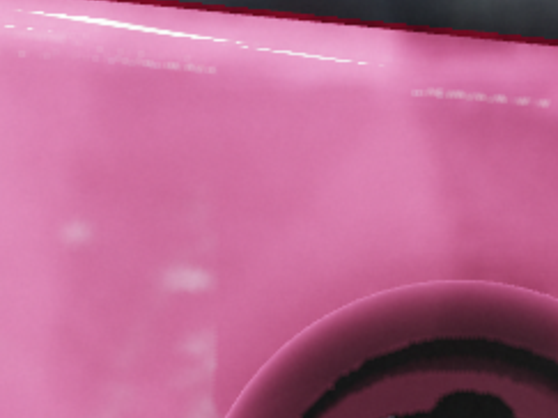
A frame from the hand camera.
<question>please estimate depth for the spot at pixel (x=462, y=361)
A) 8.5cm
B) 24.3cm
C) 5.0cm
D) 14.4cm</question>
<answer>A</answer>
<question>Find the distance between the spot at pixel (x=272, y=288) and the camera.
A) 7.2cm
B) 10.2cm</question>
<answer>B</answer>
<question>For this image, is the spot at pixel (x=95, y=109) less than 20cm away from the camera?
A) Yes
B) No</question>
<answer>A</answer>
<question>Work out how far the spot at pixel (x=462, y=361) is from the spot at pixel (x=414, y=67).
A) 6.4cm
B) 3.3cm
C) 1.7cm</question>
<answer>C</answer>
<question>I'd like the distance from the camera to the spot at pixel (x=161, y=214).
A) 23.5cm
B) 10.0cm
C) 6.5cm
D) 15.3cm</question>
<answer>B</answer>
<question>How far does the camera sit from the spot at pixel (x=375, y=159)?
A) 15.5cm
B) 9.5cm</question>
<answer>B</answer>
